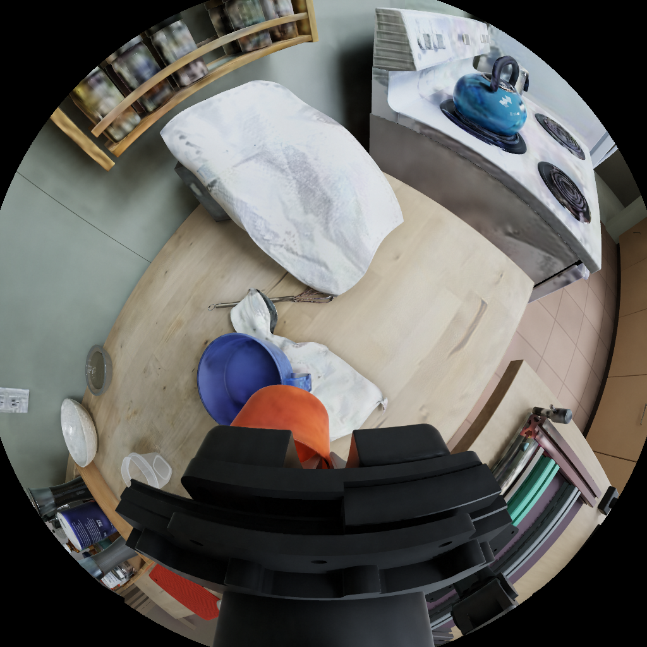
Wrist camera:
The z-distance from the camera to the white bowl near [85, 431] is 25 cm.
The distance from the camera to the blue kettle near [471, 106] comes out to 28 cm.
The small round dish near [102, 375] lies at roughly 30 cm from the camera.
Of the spot at pixel [455, 352] and the spot at pixel [152, 380], the more remote from the camera is the spot at pixel [152, 380].
Along the camera's viewing axis, the spot at pixel [450, 207] is 50 cm out.
The camera sees the white crumpled sheet near [279, 191] at a depth of 22 cm.
The camera sees the spot at pixel [479, 389] at a depth of 24 cm.
The distance from the camera to the spot at pixel [571, 423] comes out to 24 cm.
